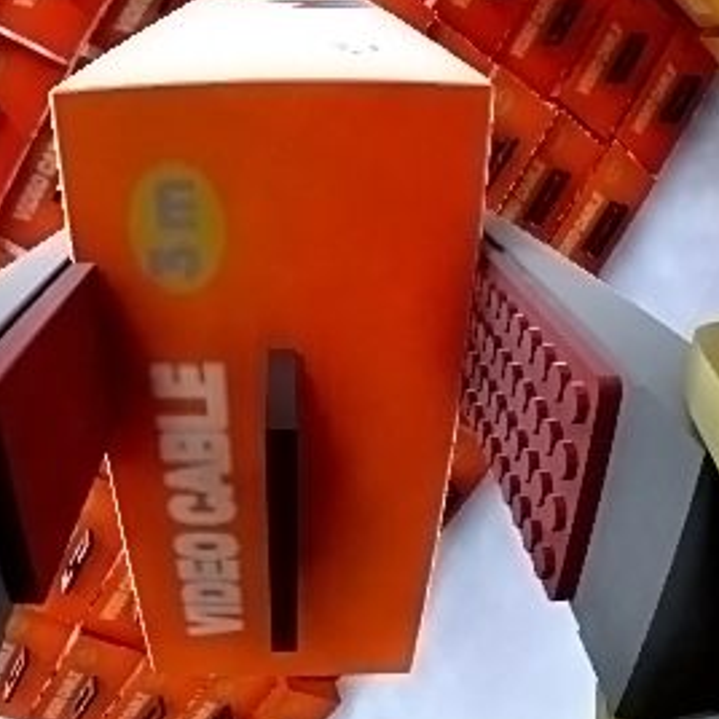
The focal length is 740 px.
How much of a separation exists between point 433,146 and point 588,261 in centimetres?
40.5

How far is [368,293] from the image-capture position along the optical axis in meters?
0.083

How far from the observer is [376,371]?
8.9 cm

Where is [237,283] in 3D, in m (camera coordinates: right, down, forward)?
(-0.013, -0.009, 0.081)

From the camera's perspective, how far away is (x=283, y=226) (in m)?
0.078

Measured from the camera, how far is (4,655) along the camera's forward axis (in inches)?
15.47

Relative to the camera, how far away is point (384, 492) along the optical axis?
0.099m

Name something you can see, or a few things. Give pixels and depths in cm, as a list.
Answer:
- orange box (264, 162): 7.4 cm

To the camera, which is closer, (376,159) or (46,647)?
(376,159)

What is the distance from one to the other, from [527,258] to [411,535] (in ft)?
0.147

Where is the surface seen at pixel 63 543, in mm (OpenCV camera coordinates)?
(-27, 17, 63)

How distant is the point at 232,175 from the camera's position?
0.075 meters

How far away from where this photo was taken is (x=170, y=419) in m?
0.090

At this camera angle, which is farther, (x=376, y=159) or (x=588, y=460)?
(x=376, y=159)

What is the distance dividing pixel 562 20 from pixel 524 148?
0.084 m

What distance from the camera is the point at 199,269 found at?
0.080m

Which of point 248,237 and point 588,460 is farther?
point 248,237
